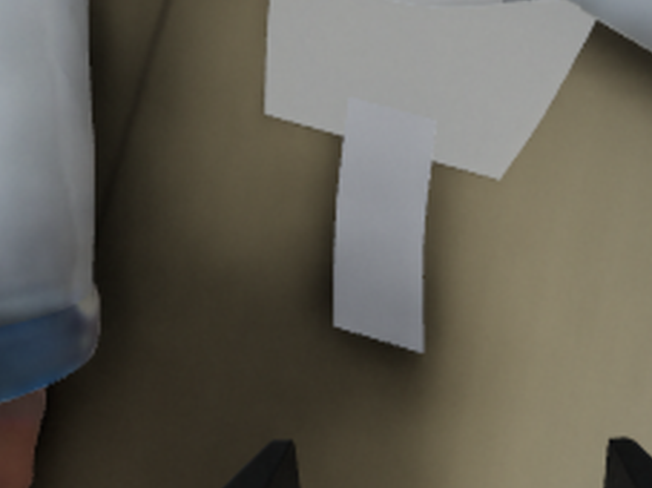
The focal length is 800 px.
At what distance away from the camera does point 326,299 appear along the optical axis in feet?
0.62

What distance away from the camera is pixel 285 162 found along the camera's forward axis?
19.5 centimetres

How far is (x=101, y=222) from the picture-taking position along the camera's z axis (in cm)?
20.0

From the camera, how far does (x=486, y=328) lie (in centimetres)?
18.2

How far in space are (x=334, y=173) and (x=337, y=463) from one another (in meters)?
0.07

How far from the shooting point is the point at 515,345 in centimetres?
18.0

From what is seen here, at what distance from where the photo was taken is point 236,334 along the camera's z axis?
0.19 metres

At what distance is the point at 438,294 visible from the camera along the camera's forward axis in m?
0.18

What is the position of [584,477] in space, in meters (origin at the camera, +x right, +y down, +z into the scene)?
(0.058, 0.052, 0.174)

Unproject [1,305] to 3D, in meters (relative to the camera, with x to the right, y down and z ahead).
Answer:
(-0.060, 0.011, 0.158)

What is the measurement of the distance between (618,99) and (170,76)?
110mm

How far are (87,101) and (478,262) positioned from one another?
93mm

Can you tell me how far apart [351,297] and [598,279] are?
57mm

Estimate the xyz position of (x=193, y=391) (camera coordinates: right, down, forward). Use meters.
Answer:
(-0.030, 0.034, 0.191)

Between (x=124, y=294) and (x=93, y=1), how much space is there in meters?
0.07

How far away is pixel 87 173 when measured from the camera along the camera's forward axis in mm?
178

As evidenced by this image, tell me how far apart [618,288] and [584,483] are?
0.145 ft

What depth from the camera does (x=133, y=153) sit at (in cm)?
20.1
